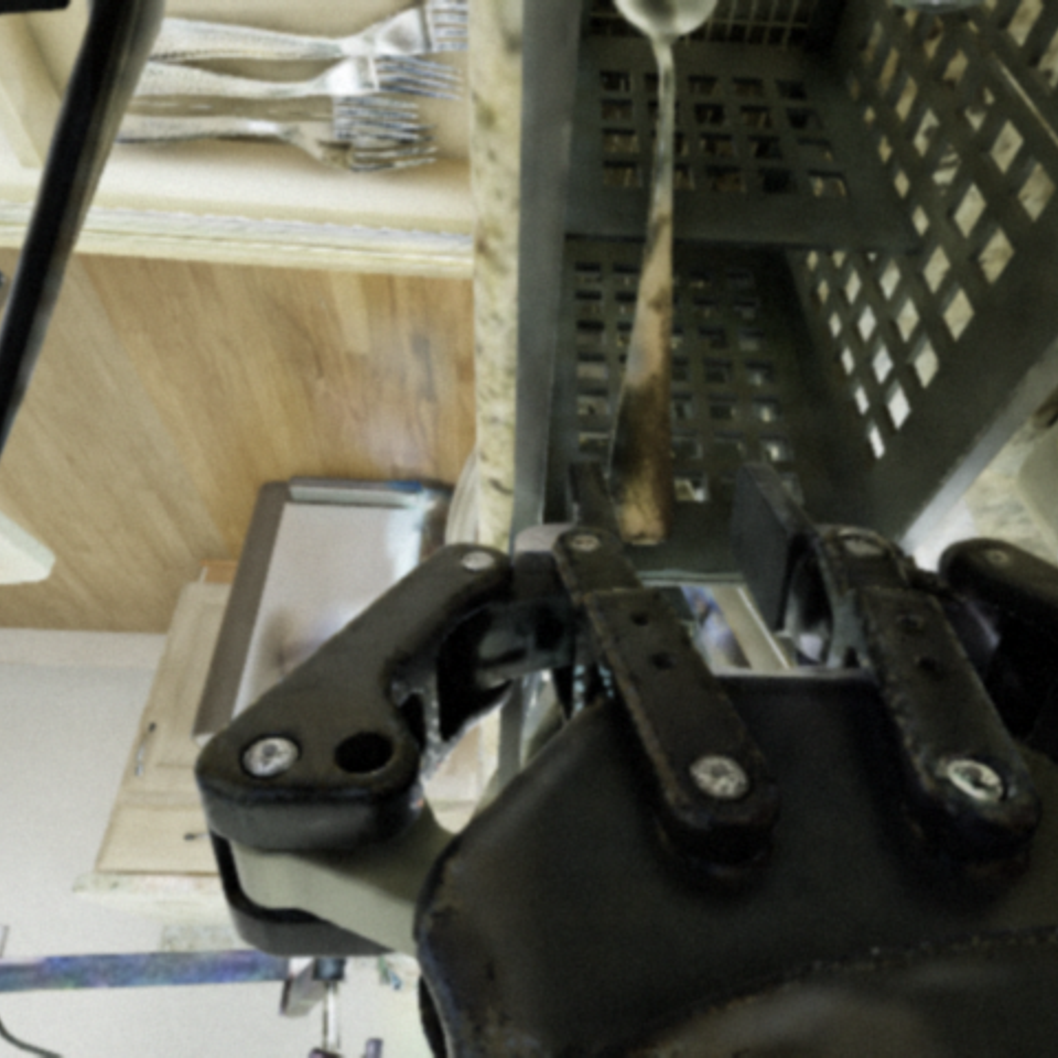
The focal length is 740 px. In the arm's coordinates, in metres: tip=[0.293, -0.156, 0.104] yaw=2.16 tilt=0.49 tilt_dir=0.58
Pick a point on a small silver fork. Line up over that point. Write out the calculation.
Small silver fork: at (314, 135)
Spot straight below the gripper: (629, 162)
Gap right in the picture ≈ -0.135 m
Gap up in the picture ≈ -0.054 m (measured parallel to the ground, though from here the point appears above the landing spot)
Picture right, in the arm's axes = (cos(yaw), sin(yaw)) = (cos(2.16), sin(2.16)) = (-0.556, 0.831)
Picture up, in the arm's axes = (-sin(yaw), cos(yaw)) = (-0.831, -0.556)
Move = gap right × picture right + gap up × picture up = -0.135 × (-0.556, 0.831) + (-0.054) × (-0.831, -0.556) = (0.120, -0.082) m
Goal = tip + move = (0.293, -0.156) + (0.120, -0.082) = (0.413, -0.238) m
Length of the move = √(0.120² + (-0.082)²) = 0.145 m
Already lined up (within 0.02 m)? 0.145 ≥ 0.02, so no
